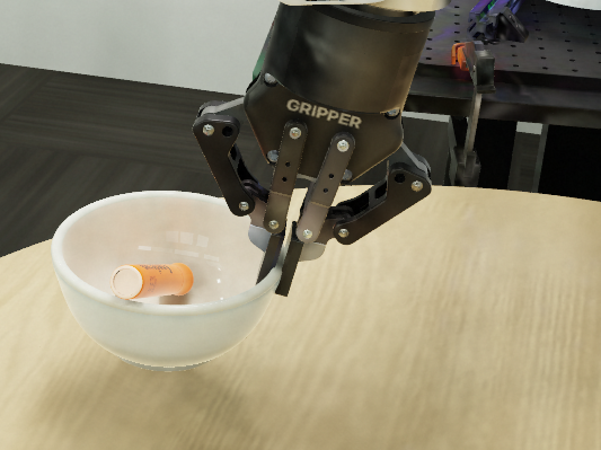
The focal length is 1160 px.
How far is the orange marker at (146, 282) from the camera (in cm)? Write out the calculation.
Real span ≈ 1.8 cm
Edges: (145, 264), (147, 297)
Apparent span = √((147 - 145)² + (297 - 264)²) = 33 px
Distance from the camera = focal length · real span / apparent span = 1160 · 1.8 / 33 = 63.3 cm
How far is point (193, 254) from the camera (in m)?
0.713
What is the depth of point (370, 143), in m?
0.596
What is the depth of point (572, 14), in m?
1.150
